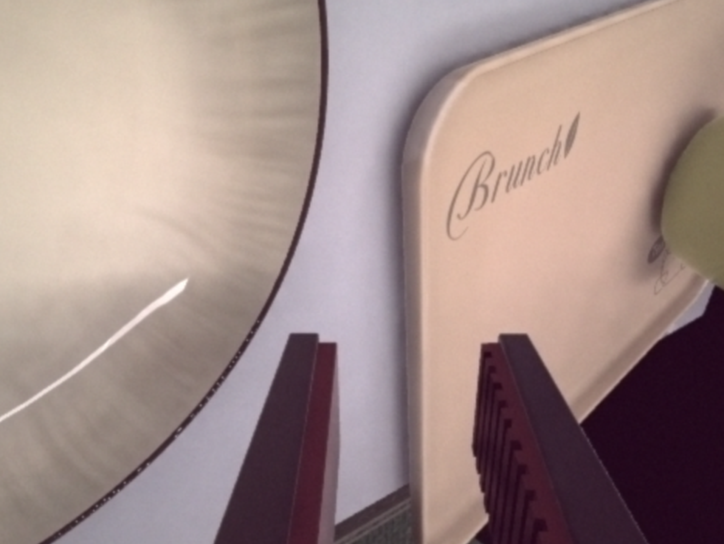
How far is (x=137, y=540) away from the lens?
0.187 metres

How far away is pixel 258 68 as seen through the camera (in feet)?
0.438

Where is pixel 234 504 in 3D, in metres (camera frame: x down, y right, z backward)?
(0.025, -0.013, -0.065)

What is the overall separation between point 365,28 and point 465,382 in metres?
0.181

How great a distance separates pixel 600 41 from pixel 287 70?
192 millimetres

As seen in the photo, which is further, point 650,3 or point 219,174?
point 650,3

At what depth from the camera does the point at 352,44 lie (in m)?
0.177

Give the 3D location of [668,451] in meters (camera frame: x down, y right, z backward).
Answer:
(0.411, 0.702, -1.385)

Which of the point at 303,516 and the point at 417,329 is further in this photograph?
the point at 417,329

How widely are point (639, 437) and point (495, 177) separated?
1396 millimetres

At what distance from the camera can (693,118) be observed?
0.390 m

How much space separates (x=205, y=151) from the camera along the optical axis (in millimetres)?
139

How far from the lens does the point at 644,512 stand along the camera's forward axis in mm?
1447

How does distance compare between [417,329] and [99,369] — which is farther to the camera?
[417,329]

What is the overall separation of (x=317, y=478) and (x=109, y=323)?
0.088m

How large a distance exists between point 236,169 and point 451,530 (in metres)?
0.278

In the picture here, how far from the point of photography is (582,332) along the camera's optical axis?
389 mm

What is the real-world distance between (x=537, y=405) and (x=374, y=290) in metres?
0.147

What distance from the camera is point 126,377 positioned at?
14.1 cm

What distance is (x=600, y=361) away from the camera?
1.439ft

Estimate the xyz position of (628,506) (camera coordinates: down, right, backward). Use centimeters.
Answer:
(57.0, 64.9, -147.4)

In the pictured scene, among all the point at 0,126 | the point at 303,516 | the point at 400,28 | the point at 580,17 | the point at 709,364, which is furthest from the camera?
the point at 709,364

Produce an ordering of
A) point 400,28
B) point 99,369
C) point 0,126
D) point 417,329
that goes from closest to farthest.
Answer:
point 0,126 < point 99,369 < point 400,28 < point 417,329
